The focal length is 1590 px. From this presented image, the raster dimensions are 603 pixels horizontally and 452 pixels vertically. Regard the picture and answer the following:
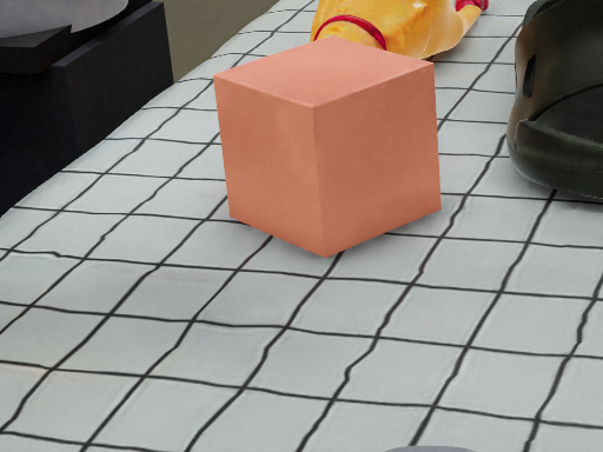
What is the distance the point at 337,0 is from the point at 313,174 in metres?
0.224

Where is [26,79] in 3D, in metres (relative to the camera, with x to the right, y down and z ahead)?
(-0.171, -0.091, 0.992)

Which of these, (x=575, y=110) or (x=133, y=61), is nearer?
(x=575, y=110)

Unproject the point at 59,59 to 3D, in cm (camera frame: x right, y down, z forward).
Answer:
(-15.0, -10.4, 99.1)

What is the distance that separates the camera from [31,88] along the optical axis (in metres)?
0.994

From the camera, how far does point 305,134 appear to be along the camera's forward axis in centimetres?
66.0

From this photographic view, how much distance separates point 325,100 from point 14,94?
1.291 ft

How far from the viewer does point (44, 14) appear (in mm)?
993

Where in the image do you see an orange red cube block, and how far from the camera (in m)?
[352, 153], 0.672 m

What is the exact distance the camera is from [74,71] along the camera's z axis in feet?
3.248

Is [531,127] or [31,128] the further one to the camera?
[31,128]

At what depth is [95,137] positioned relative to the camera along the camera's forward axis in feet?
3.348

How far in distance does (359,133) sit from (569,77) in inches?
4.60

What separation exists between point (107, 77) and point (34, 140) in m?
0.064

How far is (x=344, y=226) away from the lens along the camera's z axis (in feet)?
2.231

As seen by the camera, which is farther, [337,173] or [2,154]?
[2,154]

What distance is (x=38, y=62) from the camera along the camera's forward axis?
0.968 m

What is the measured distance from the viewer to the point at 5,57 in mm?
973
